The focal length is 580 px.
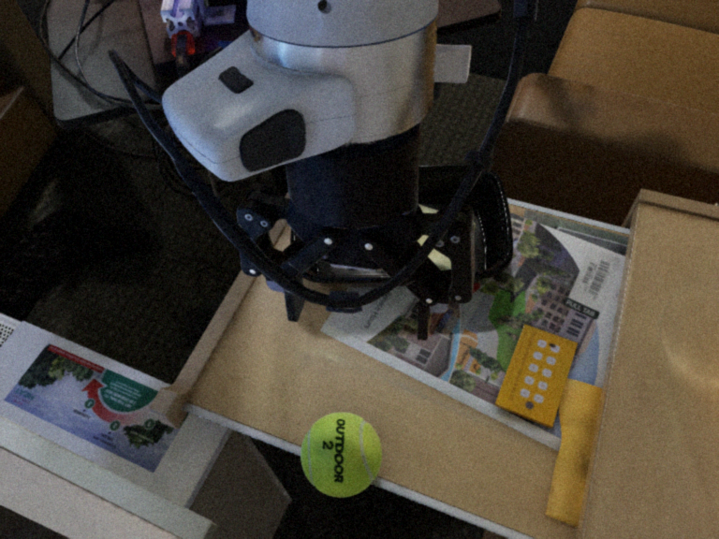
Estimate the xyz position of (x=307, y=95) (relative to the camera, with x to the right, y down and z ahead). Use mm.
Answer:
(-22, -73, 243)

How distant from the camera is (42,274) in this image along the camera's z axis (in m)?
1.47

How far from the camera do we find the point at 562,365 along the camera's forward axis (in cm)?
53.4

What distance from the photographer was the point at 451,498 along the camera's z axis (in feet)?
1.60

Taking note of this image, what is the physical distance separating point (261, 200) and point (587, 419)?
345 mm

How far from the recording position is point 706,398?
48.5 centimetres

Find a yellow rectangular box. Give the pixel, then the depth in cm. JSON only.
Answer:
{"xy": [532, 391], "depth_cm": 52.2}

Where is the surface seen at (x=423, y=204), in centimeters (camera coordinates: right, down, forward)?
(7.3, -7.4, 65.7)

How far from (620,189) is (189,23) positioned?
1.946 feet

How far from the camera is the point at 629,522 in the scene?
43.6 cm

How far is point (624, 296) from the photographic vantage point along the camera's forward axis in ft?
1.78

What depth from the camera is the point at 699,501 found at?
441 mm

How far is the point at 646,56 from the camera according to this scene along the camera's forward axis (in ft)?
3.70

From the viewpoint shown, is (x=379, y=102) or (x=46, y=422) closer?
(x=379, y=102)

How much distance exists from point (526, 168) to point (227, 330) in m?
0.46

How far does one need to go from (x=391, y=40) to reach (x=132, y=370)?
544 mm

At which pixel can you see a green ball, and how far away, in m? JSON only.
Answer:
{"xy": [337, 451], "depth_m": 0.448}

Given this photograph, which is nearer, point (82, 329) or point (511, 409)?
point (511, 409)
